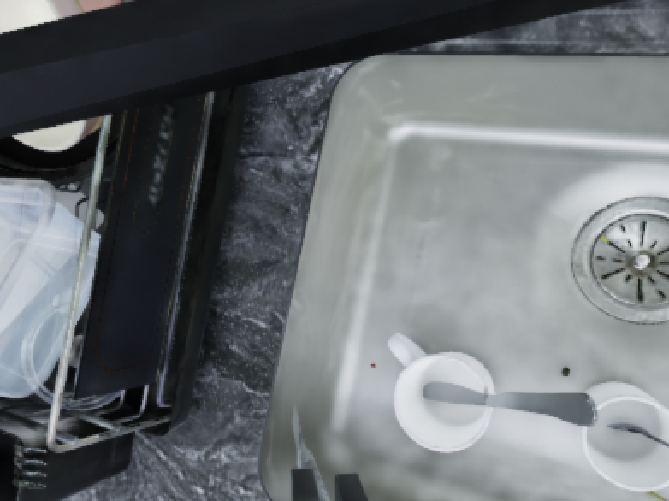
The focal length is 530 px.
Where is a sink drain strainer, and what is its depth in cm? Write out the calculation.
Pixel: (651, 255)
Endpoints: (645, 215), (645, 305)
Size in pixels = 305 - 215 = 90 px
Actual size ~ 8.1 cm
Distance = focal length * actual size / size in pixels = 530 * 8.1 / 90 = 47.7 cm
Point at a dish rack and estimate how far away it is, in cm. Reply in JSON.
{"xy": [173, 163], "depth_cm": 39.2}
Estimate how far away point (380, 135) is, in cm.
56.1
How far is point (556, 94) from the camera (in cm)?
44.3
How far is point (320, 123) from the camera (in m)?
0.453
